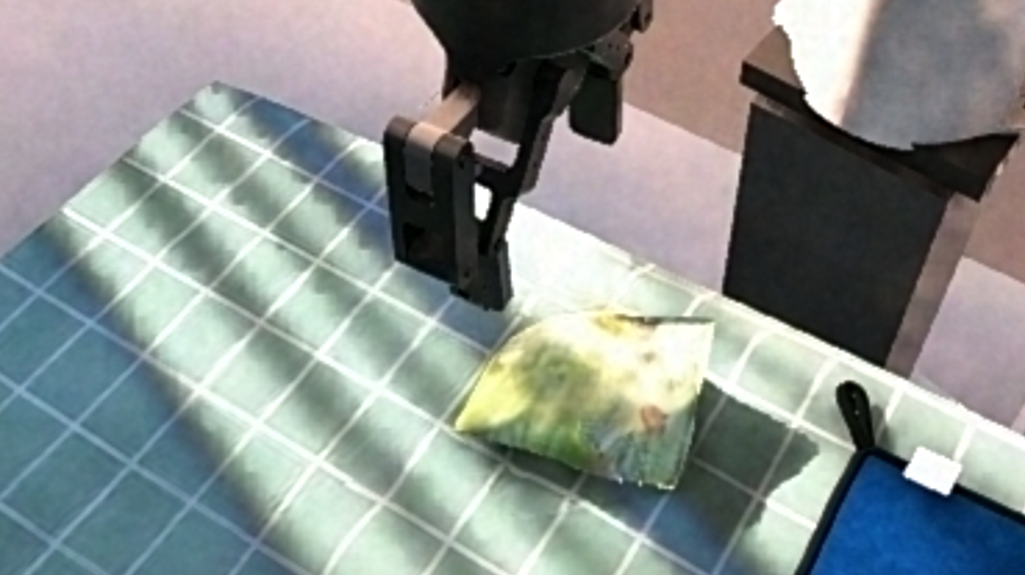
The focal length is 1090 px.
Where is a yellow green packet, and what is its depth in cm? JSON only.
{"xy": [629, 390], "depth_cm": 53.8}
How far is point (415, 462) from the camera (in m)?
0.538
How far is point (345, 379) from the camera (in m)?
0.567
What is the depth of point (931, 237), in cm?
68.2
